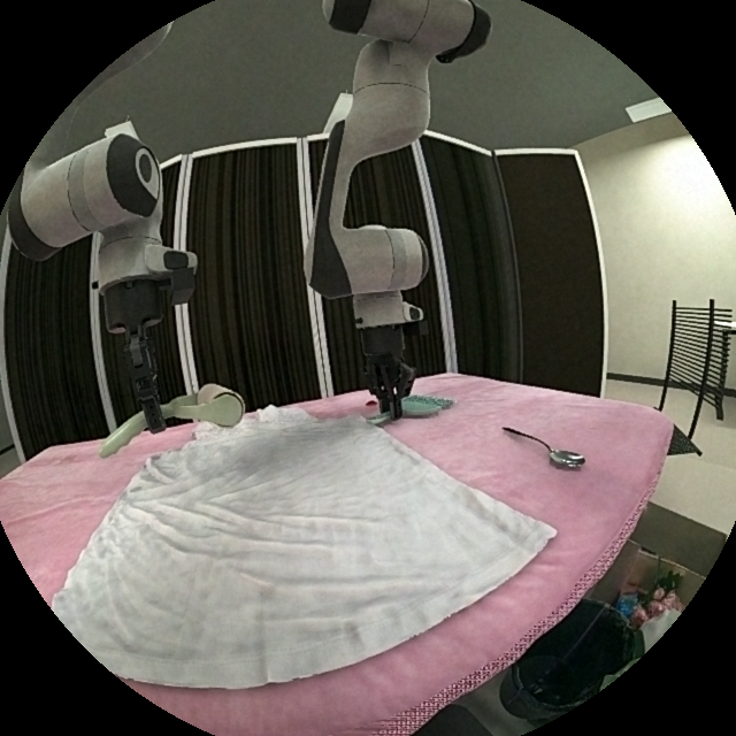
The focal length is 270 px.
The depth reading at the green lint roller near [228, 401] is 27.6 centimeters.
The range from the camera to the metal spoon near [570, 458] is 25.4 centimeters.
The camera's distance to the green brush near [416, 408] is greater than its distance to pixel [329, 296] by 14.7 centimeters.
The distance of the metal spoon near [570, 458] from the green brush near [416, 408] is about 29.8 centimeters.
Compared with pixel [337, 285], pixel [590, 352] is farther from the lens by 71.8 centimeters.
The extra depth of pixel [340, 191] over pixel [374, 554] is 11.2 centimeters.
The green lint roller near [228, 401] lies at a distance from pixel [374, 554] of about 21.5 centimeters.
